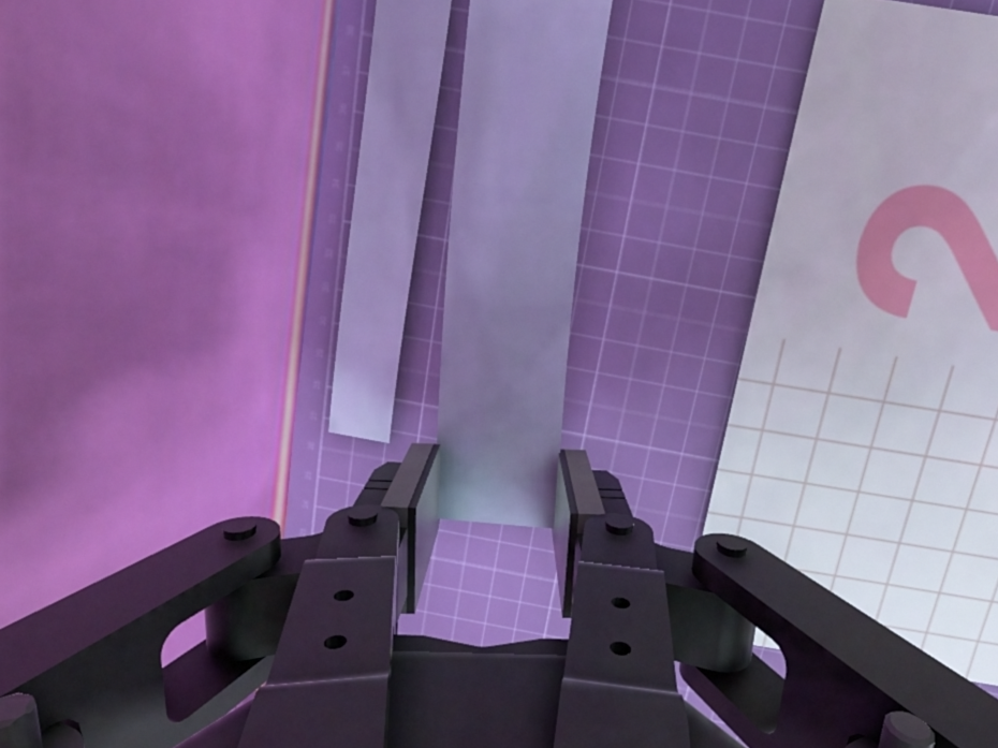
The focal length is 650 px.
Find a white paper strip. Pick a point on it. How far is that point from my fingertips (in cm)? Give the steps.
Where the fingertips would meet: at (496, 496), depth ≈ 15.1 cm
White paper strip: at (507, 126), depth ≈ 13.9 cm
Forward = object depth - fingertip depth = 13.9 - 15.1 = -1.2 cm
Right of the fingertips ≈ 0.3 cm
Down from the fingertips ≈ -8.2 cm
Total distance = sqrt(forward^2 + right^2 + down^2) = sqrt((-1.2)^2 + 0.3^2 + (-8.2)^2) = 8.3 cm
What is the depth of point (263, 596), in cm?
10.1
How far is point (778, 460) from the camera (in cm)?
19.1
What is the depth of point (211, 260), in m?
0.14
